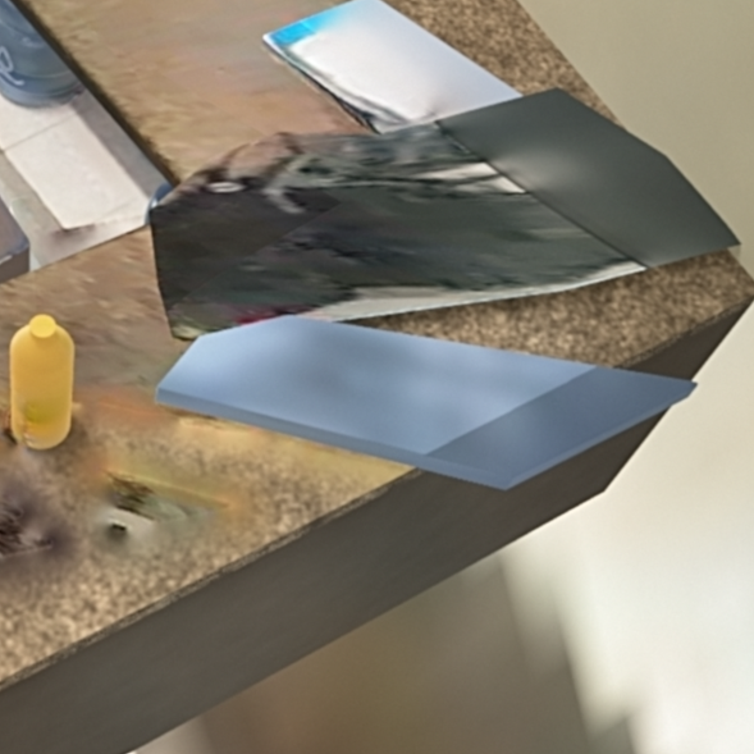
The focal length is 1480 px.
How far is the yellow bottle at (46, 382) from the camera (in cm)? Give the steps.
Physical span ≈ 9.2 cm
Endpoints: (11, 382), (72, 382)
Apparent span = 72 - 11 = 61 px
Depth = focal length · physical span / apparent span = 1480 · 9.2 / 61 = 223.2 cm
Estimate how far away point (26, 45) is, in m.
3.558
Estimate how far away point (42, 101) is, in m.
3.733
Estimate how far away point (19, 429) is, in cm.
235.5
